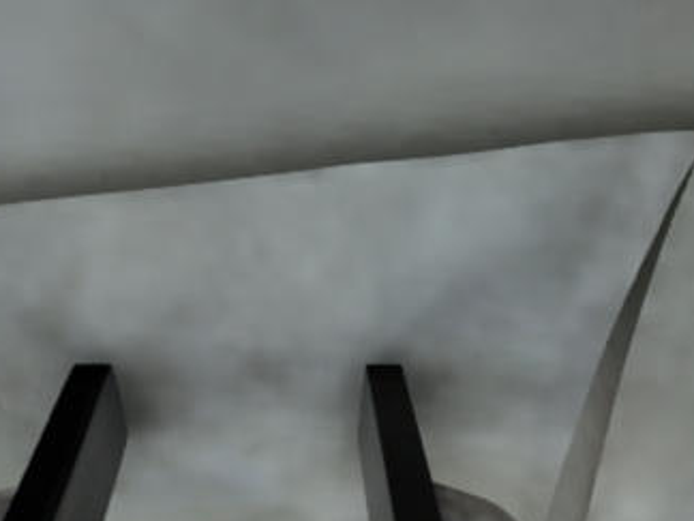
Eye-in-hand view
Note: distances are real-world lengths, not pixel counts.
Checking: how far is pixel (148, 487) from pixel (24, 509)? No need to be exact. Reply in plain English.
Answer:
Somewhere around 5 centimetres.
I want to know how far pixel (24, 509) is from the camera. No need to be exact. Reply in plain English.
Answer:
Its depth is about 8 centimetres.
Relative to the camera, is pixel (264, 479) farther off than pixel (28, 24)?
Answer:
Yes.
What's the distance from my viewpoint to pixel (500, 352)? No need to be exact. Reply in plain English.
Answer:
About 11 centimetres.
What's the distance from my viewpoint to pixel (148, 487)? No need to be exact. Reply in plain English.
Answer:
Roughly 12 centimetres from the viewpoint.
